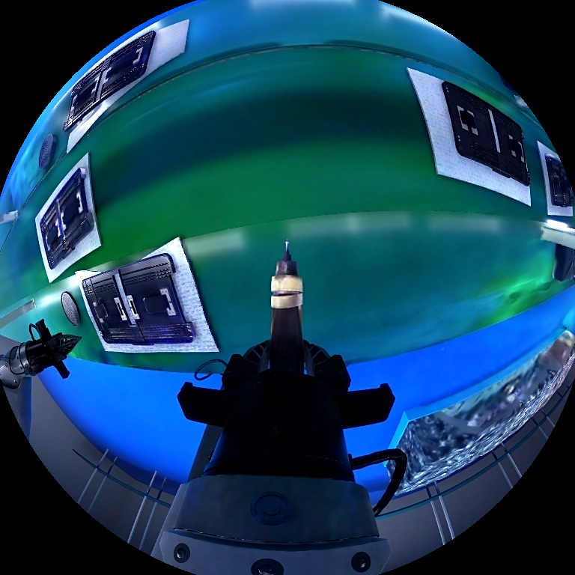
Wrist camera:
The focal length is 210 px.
Q: How much farther forward along the approach axis is the green conveyor belt at x=296, y=121 than the fingertips, in m?
A: 0.082 m
Q: To point the jaws dead-on at the white mat at x=463, y=168, how much should they move horizontally and vertically in the end effector's frame, in m?
A: right: 0.302 m and up: 0.250 m
Q: What's the planar correction from the current tool axis to the green conveyor belt at x=296, y=121, in m?
A: right: 0.013 m and up: 0.278 m
Q: Robot, how far forward along the gripper's pointing direction is the white mat at x=463, y=168 from your fingertips, in m?
A: 0.071 m
